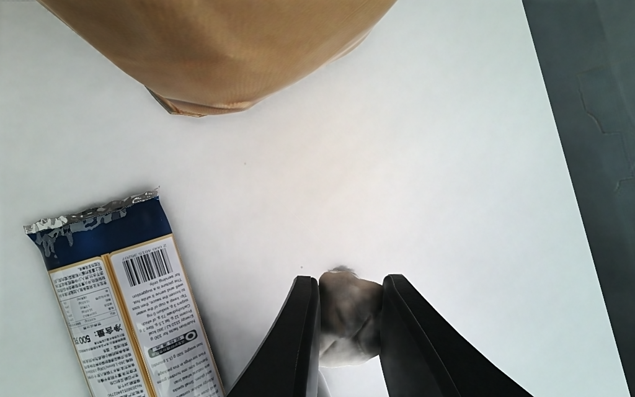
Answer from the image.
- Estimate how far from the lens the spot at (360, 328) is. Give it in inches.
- That's 3.3 in.
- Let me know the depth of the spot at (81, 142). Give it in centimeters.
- That's 25.1 cm.
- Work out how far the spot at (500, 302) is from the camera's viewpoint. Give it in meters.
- 0.323 m or so.
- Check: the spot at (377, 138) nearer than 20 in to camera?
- Yes.
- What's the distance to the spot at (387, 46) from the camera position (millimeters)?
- The depth is 299 mm.
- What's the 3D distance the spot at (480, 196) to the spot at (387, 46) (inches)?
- Around 6.8 in, point to point.
